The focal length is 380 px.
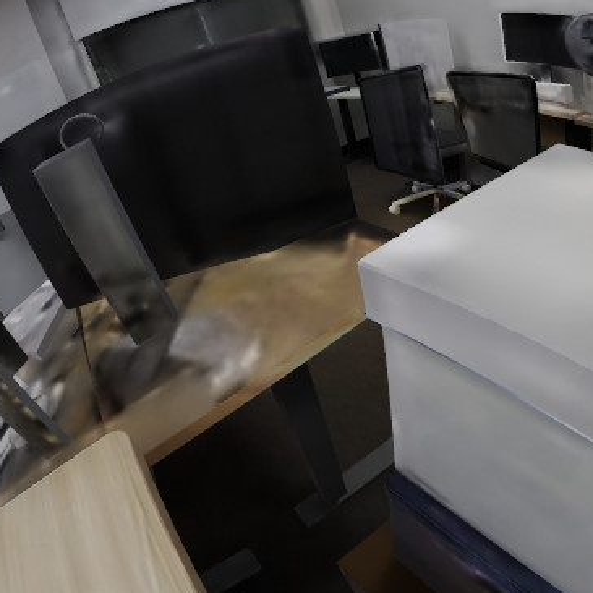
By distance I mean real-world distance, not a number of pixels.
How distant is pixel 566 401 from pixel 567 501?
0.090 metres

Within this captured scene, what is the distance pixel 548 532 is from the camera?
191mm

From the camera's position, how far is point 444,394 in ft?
0.733

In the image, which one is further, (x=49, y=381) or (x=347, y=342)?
(x=347, y=342)

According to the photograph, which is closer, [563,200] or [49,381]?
[563,200]

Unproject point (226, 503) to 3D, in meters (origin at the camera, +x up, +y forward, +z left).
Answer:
(-0.664, 1.092, 0.225)

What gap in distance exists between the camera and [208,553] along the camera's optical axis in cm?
95.2

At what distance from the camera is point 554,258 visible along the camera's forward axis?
7.02 inches

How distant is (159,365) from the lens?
0.541 meters

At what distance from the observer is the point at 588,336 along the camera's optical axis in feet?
0.433

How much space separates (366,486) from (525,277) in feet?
3.397

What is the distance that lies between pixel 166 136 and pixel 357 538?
1.069 metres

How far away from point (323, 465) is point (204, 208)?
65.0 cm

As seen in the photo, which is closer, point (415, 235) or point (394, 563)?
point (415, 235)

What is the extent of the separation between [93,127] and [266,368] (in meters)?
0.462

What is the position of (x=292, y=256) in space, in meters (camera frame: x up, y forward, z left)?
(0.073, 0.700, 0.007)

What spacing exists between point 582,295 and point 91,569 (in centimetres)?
39.8

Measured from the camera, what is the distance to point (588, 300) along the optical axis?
0.485 feet

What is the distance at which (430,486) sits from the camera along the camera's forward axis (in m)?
0.307

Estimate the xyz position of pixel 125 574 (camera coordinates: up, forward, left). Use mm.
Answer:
(-219, 225, 136)

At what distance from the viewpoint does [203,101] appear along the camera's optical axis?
56.0cm

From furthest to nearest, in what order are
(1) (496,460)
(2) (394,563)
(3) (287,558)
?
(3) (287,558), (2) (394,563), (1) (496,460)

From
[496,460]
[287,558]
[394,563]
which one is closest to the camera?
[496,460]
